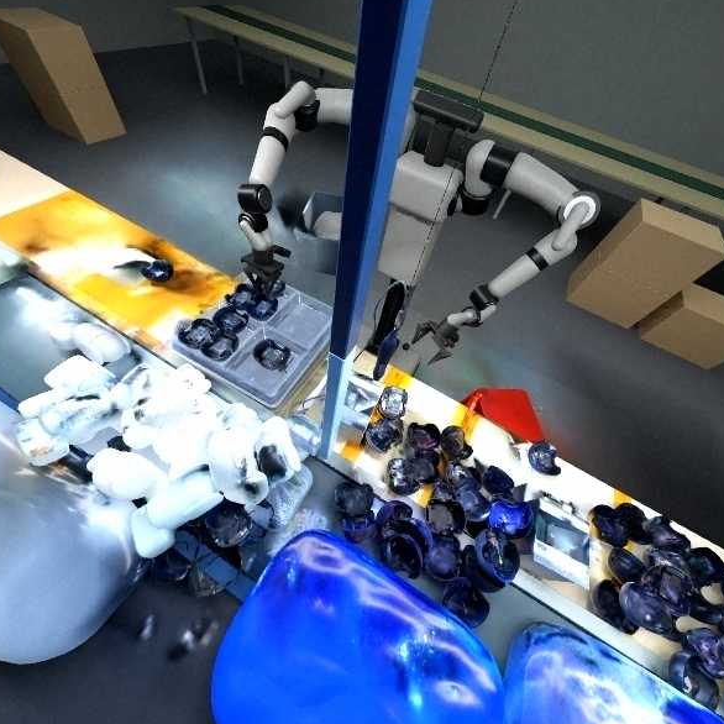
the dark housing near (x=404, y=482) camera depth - 32.2 in
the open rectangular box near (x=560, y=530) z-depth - 28.7 in
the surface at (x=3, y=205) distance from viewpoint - 47.8 in
